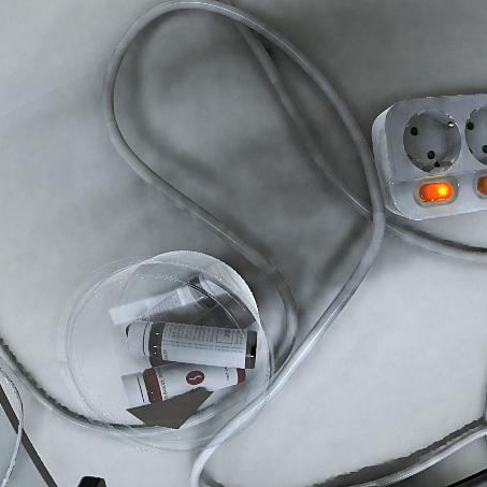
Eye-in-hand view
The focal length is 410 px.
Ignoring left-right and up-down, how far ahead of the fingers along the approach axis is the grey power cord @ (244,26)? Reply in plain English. The axial distance from the jaws to the grey power cord @ (244,26) is 14.6 centimeters.
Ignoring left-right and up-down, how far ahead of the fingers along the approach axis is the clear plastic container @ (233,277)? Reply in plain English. The axial distance from the jaws to the clear plastic container @ (233,277) is 12.4 centimeters.
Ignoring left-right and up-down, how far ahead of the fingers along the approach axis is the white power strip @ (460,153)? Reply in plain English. The axial distance from the jaws to the white power strip @ (460,153) is 11.2 centimeters.
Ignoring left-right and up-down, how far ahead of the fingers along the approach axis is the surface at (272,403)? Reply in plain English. The axial distance from the jaws to the surface at (272,403) is 15.3 centimeters.
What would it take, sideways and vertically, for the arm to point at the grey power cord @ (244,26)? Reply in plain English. Getting the TCP in line with the grey power cord @ (244,26) takes 0.1 centimeters to the right and 21.0 centimeters up.
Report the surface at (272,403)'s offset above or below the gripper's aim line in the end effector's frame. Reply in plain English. The gripper's vertical error to the surface at (272,403), expressed in its own frame, is 5.8 centimeters down.
